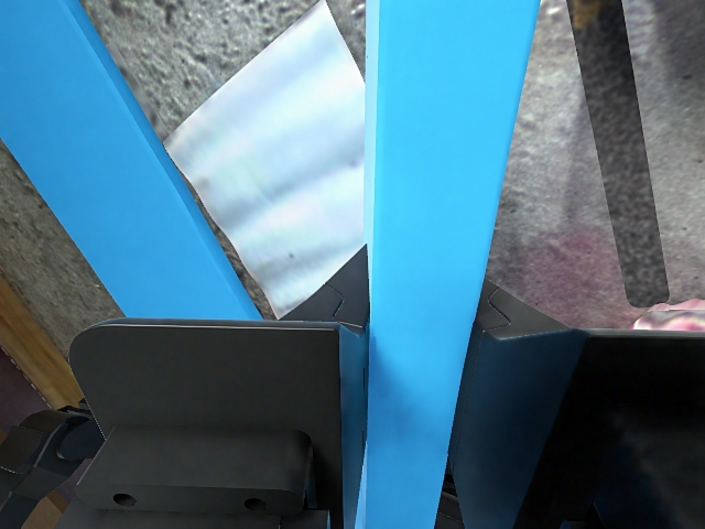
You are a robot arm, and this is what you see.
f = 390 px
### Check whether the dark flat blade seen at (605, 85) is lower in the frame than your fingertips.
No.

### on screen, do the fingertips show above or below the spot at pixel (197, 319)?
In the camera image, the fingertips are above the spot at pixel (197, 319).

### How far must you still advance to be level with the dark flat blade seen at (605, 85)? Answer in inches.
Around 5.7 in to go.

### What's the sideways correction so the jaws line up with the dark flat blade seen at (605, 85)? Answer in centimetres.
Probably 12.3 cm right.

